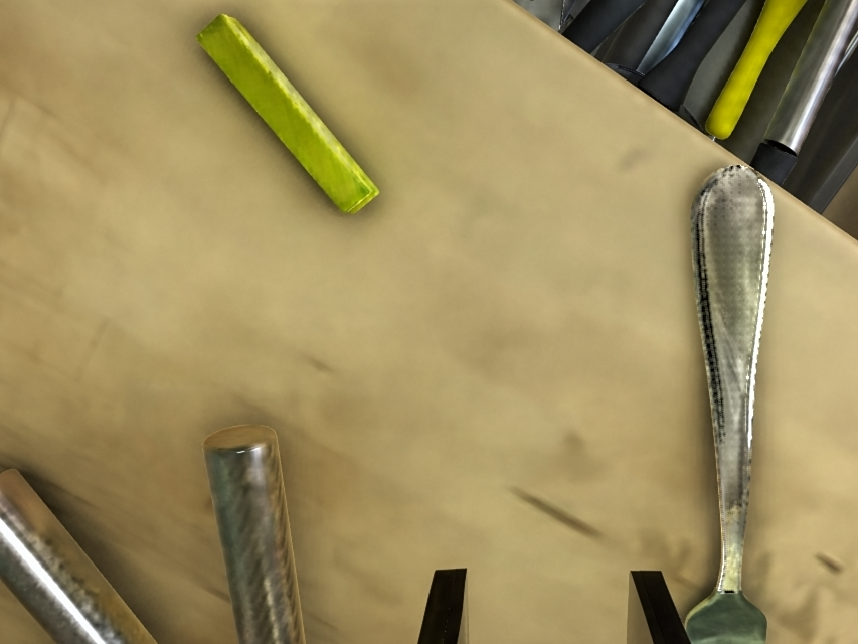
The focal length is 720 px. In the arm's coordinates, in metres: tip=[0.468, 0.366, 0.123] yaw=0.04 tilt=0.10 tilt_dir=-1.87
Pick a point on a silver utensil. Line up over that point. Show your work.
Silver utensil: at (734, 261)
Spot straight below the gripper: (545, 455)
Offset right in the image: about 0.052 m
Offset up in the image: about 0.063 m
Image right, in the arm's axes = (cos(yaw), sin(yaw)) = (cos(0.04), sin(0.04)) = (0.999, 0.040)
Image up, in the arm's axes = (-sin(yaw), cos(yaw)) = (-0.040, 0.999)
Move = offset right * image right + offset up * image up = 0.052 * (0.999, 0.040) + 0.063 * (-0.040, 0.999) = (0.049, 0.065) m
Target = tip + move = (0.468, 0.366) + (0.049, 0.065) = (0.517, 0.431) m
Distance to move = sqrt(0.049^2 + 0.065^2) = 0.081 m
Lined up before the move (within 0.02 m)? 0.081 >= 0.02, so no
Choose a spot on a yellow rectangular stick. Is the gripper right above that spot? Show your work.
Yellow rectangular stick: at (232, 44)
Spot straight below the gripper: (545, 455)
Offset right in the image: about -0.079 m
Offset up in the image: about 0.118 m
Image right, in the arm's axes = (cos(yaw), sin(yaw)) = (cos(0.04), sin(0.04)) = (0.999, 0.040)
Image up, in the arm's axes = (-sin(yaw), cos(yaw)) = (-0.040, 0.999)
Move = offset right * image right + offset up * image up = -0.079 * (0.999, 0.040) + 0.118 * (-0.040, 0.999) = (-0.084, 0.115) m
Target = tip + move = (0.468, 0.366) + (-0.084, 0.115) = (0.384, 0.481) m
Distance to move = sqrt((-0.084)^2 + 0.115^2) = 0.142 m
Lined up (within 0.02 m)? 0.142 >= 0.02, so no
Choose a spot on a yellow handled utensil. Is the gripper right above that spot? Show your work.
Yellow handled utensil: at (744, 85)
Spot straight below the gripper: (545, 455)
Offset right in the image: about 0.096 m
Offset up in the image: about 0.112 m
Image right, in the arm's axes = (cos(yaw), sin(yaw)) = (cos(0.04), sin(0.04)) = (0.999, 0.040)
Image up, in the arm's axes = (-sin(yaw), cos(yaw)) = (-0.040, 0.999)
Move = offset right * image right + offset up * image up = 0.096 * (0.999, 0.040) + 0.112 * (-0.040, 0.999) = (0.091, 0.116) m
Target = tip + move = (0.468, 0.366) + (0.091, 0.116) = (0.559, 0.482) m
Distance to move = sqrt(0.091^2 + 0.116^2) = 0.147 m
Lined up (within 0.02 m)? 0.147 >= 0.02, so no
